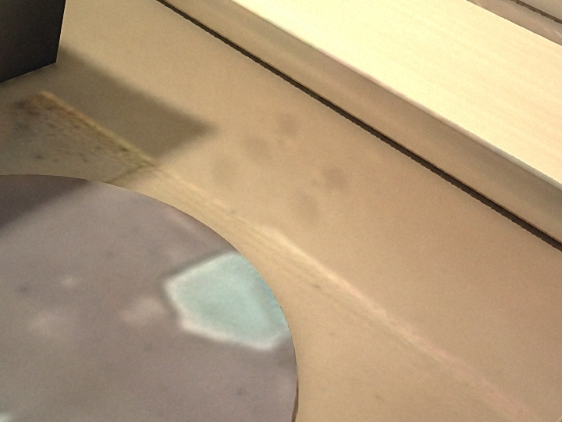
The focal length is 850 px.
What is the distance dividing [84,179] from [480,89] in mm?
142

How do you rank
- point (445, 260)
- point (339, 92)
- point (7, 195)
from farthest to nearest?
point (339, 92) > point (445, 260) > point (7, 195)

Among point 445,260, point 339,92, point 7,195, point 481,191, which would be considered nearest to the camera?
point 7,195

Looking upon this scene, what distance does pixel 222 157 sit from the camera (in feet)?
0.874

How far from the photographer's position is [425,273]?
24.1 centimetres

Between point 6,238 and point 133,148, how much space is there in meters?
0.059

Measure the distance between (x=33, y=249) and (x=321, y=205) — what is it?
8.8cm

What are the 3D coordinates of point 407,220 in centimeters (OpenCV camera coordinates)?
(3.8, 0.3, 26.0)

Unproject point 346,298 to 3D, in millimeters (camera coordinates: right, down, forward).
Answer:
(17, 23, 226)

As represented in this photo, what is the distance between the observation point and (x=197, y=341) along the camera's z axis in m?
0.200

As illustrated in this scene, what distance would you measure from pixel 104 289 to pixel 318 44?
134 millimetres

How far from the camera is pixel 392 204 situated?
0.265 metres

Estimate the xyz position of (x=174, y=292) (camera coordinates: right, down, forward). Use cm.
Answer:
(-2.7, 2.0, 21.1)

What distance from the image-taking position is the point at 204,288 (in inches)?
8.44

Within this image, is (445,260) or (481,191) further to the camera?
(481,191)

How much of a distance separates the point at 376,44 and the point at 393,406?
15.2 centimetres

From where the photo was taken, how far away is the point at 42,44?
11.00 inches

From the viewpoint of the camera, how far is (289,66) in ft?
1.019

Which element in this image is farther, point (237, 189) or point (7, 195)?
point (237, 189)

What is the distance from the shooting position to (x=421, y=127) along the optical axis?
281 millimetres

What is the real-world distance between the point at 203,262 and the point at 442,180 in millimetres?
98

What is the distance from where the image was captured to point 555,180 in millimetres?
257

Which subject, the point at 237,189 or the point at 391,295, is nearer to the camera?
the point at 391,295
